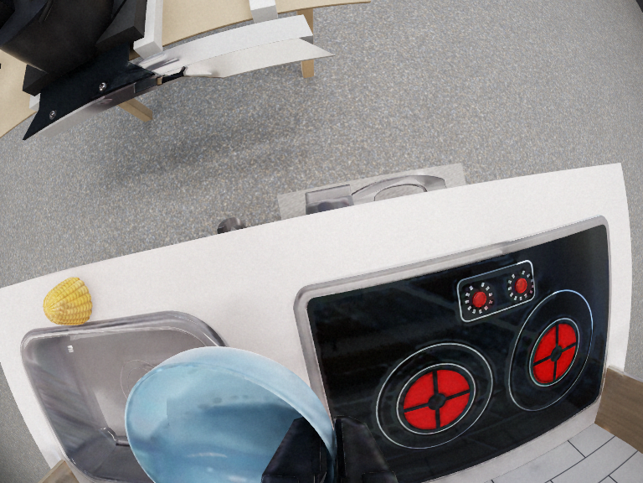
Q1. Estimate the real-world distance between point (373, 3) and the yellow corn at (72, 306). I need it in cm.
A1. Close to 101.4 cm.

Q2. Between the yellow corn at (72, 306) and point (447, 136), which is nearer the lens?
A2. The closer one is the yellow corn at (72, 306).

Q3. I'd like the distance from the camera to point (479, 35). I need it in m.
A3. Estimated at 0.744 m.

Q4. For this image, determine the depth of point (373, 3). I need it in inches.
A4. That's 29.0 in.

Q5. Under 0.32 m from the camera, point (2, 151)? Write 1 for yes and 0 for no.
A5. 0

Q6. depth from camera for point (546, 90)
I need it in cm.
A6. About 75.4 cm from the camera.

